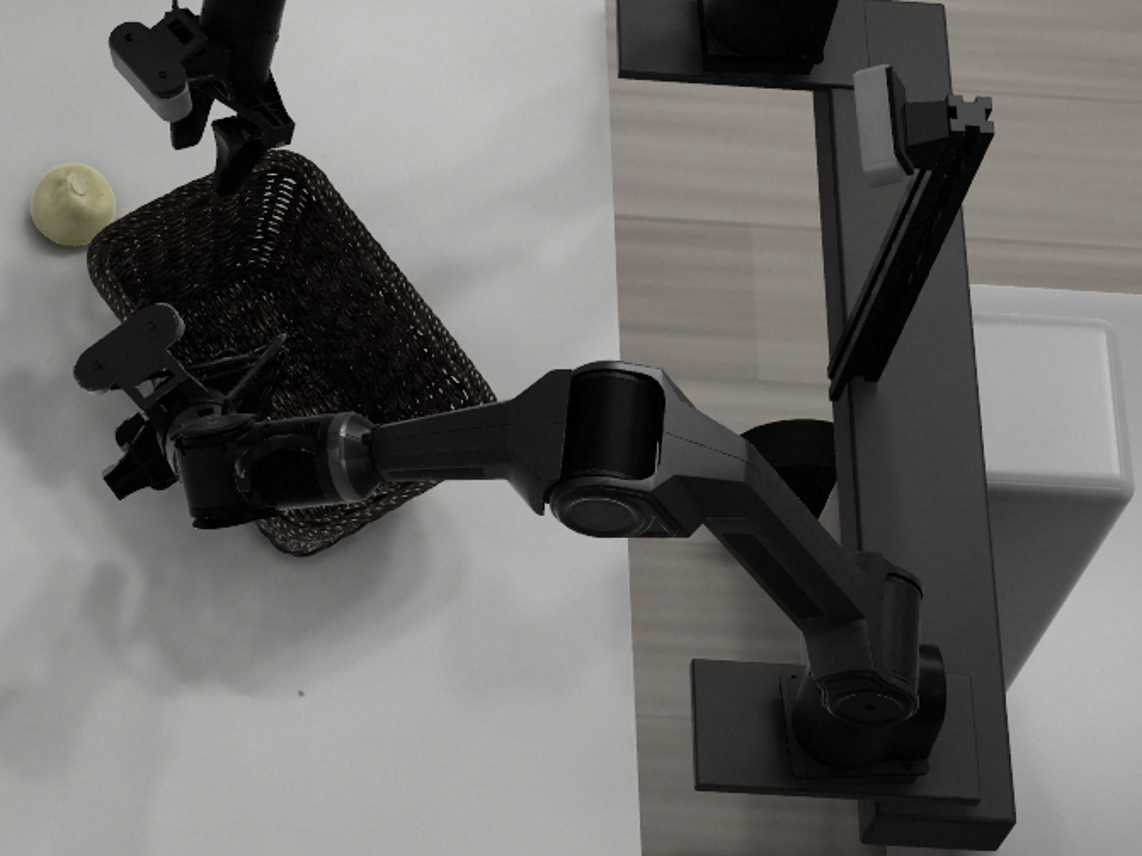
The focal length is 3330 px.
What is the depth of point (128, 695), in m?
2.356
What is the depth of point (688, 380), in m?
3.391
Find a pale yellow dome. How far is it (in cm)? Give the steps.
Location: (87, 201)
Endpoints: (41, 232), (101, 176)
Size in the image = √((101 − 41)² + (232 − 176)²) = 82 px
Physical size ≈ 6.3 cm
Depth = focal length × physical size ÷ size in the image = 3330 × 6.3 ÷ 82 = 255.8 cm
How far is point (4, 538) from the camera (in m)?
2.409
